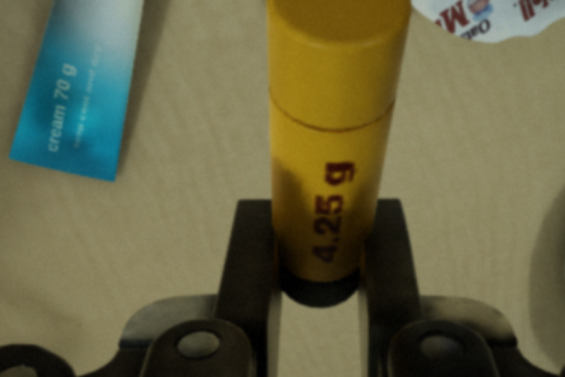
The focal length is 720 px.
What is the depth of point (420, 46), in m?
0.344
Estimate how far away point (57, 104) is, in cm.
32.0
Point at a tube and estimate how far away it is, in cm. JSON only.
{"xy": [63, 117], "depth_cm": 32.5}
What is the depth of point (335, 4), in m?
0.077
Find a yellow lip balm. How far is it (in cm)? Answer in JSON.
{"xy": [335, 164], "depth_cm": 8.9}
